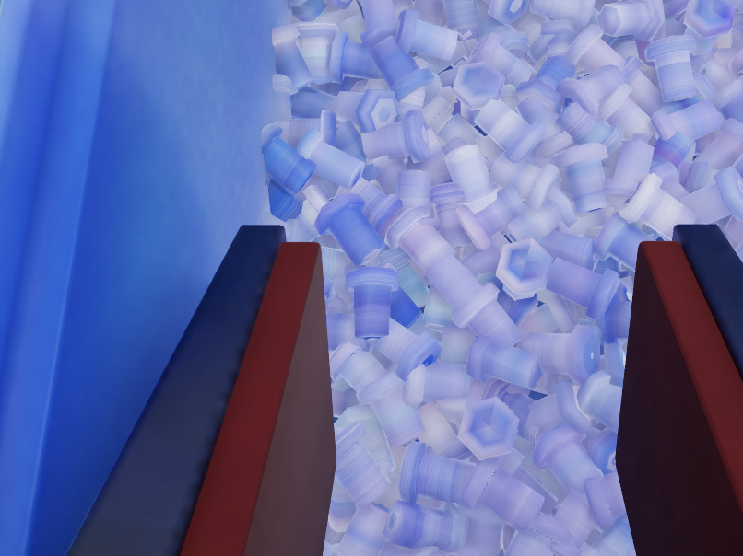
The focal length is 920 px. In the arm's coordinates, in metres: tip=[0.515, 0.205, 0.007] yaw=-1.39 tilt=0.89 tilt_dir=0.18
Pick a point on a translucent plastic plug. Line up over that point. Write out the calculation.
Translucent plastic plug: pixel (489, 422)
Where the gripper would land: (470, 408)
Error right in the picture: about 0.002 m
Error up in the picture: about -0.001 m
Picture right, in the arm's axes = (cos(yaw), sin(yaw)) = (cos(-1.39), sin(-1.39)) = (0.180, -0.984)
Picture up, in the arm's axes = (-sin(yaw), cos(yaw)) = (0.984, 0.180)
Move = error right * picture right + error up * picture up = 0.002 * (0.180, -0.984) + (-0.001) * (0.984, 0.180) = (-0.001, -0.002) m
New position = tip + move = (0.515, 0.205) + (-0.001, -0.002) = (0.514, 0.203) m
Length of the move = sqrt((-0.001)^2 + (-0.002)^2) = 0.002 m
Lined up before the move (within 0.02 m)? 0.002 < 0.02, so yes
